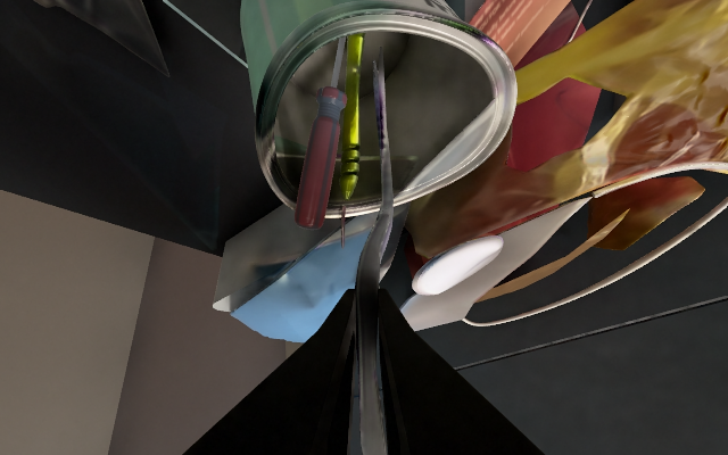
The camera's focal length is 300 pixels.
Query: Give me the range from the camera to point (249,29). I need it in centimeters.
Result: 10.6 cm
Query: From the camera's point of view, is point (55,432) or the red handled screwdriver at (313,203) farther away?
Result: point (55,432)
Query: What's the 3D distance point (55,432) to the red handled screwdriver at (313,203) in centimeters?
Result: 101.5 cm
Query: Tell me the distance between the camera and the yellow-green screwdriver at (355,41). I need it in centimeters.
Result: 15.9 cm
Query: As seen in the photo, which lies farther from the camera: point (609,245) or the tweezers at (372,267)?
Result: point (609,245)
